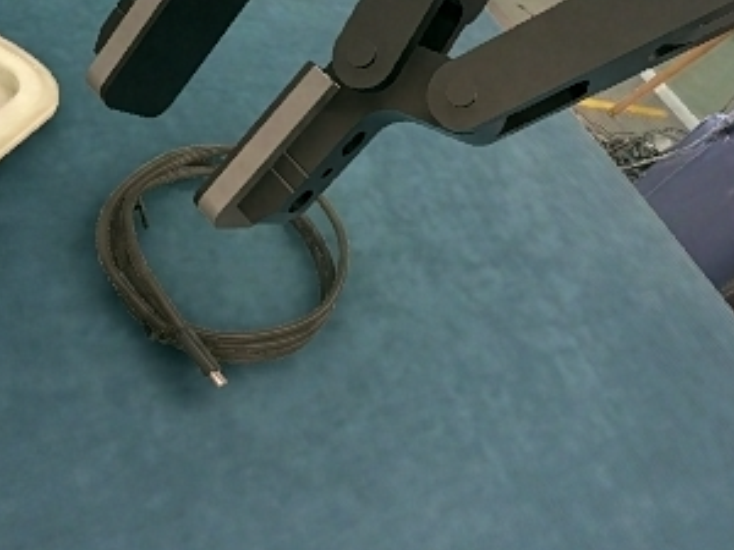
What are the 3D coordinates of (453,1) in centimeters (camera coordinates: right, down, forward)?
(1.7, -5.3, 11.6)

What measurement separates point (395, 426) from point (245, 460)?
72 millimetres

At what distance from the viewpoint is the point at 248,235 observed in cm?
31.0

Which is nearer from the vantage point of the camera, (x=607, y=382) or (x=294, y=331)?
(x=294, y=331)

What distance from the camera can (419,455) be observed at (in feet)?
0.934

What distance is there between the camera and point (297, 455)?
257mm

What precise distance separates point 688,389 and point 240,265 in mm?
291

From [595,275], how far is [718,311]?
4.63 inches

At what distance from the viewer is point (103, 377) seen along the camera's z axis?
0.237 metres

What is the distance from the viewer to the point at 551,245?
0.430 metres

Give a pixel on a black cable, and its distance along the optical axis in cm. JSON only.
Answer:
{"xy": [277, 343], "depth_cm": 26.6}

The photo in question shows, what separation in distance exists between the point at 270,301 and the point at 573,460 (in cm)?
17.1

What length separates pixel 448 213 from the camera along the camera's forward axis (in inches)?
15.65

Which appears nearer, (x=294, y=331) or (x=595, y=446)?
(x=294, y=331)

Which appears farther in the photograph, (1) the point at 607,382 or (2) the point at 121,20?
(1) the point at 607,382

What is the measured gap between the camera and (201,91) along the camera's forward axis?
355 mm

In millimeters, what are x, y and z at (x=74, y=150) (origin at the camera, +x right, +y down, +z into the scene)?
(-140, -60, 289)

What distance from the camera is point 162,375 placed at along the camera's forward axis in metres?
0.249
